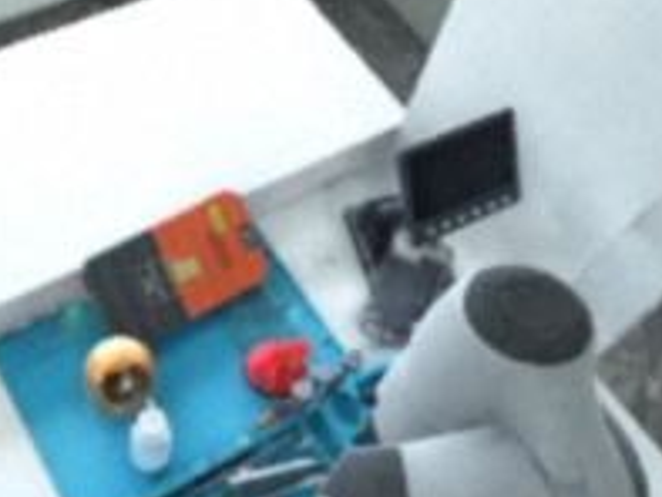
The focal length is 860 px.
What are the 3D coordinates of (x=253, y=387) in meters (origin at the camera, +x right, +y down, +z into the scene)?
(-0.081, 0.141, 0.858)

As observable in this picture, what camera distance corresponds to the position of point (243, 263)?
35.65 inches

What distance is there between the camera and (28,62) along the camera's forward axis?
0.950 meters

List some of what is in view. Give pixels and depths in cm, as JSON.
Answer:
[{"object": "black microscope", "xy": [441, 189], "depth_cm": 80.8}, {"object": "orange black box", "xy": [119, 280], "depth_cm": 83.1}, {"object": "red suction cup", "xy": [270, 364], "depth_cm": 79.5}, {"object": "gold rounded container", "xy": [99, 364], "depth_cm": 77.2}]

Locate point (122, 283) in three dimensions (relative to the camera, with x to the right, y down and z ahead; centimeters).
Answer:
(-21.0, 3.5, 83.3)

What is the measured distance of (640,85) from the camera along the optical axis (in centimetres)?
73.2

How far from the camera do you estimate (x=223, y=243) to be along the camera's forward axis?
89.1cm

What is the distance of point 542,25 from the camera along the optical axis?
786mm

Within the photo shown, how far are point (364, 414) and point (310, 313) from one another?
12.5 centimetres

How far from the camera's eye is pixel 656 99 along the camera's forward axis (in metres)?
0.724

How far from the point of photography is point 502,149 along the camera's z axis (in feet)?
2.741

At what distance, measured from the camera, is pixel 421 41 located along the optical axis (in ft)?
7.685
